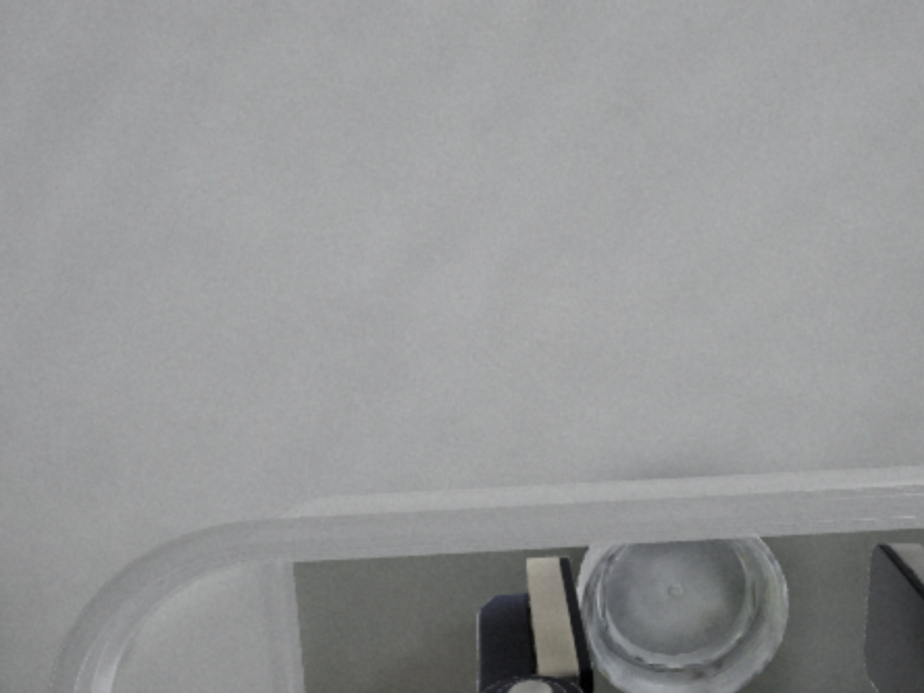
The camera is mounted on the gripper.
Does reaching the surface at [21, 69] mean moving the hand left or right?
Left.
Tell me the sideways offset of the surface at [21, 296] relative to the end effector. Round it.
10 centimeters left.
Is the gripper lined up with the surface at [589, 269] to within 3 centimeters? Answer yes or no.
No.
